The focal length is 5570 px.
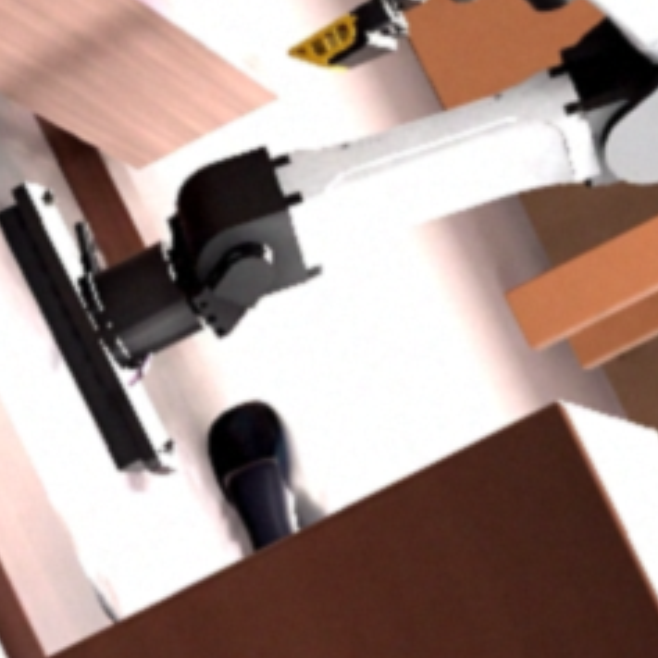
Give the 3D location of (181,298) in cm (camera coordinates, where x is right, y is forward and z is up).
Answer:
(-9.2, 347.4, 1.9)

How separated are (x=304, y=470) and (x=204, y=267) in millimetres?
388

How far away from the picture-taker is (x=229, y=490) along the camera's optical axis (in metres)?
3.786

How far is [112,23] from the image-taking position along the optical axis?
3.482 m

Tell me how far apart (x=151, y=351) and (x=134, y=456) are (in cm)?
7.1

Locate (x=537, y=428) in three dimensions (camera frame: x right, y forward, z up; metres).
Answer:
(0.068, 1.831, -0.033)

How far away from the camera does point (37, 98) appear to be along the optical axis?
3584 mm

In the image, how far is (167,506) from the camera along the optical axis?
357.7 cm

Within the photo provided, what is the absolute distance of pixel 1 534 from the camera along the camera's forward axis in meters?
2.413

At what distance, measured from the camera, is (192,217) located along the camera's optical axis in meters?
3.470

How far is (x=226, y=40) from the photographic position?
149.18 inches

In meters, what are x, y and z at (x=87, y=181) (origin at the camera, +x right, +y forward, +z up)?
(-0.166, 3.815, 0.101)

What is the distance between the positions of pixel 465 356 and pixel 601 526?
3.779 meters

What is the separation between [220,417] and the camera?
3.823 meters

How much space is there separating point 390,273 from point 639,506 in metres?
3.431

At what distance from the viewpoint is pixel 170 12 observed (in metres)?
3.571
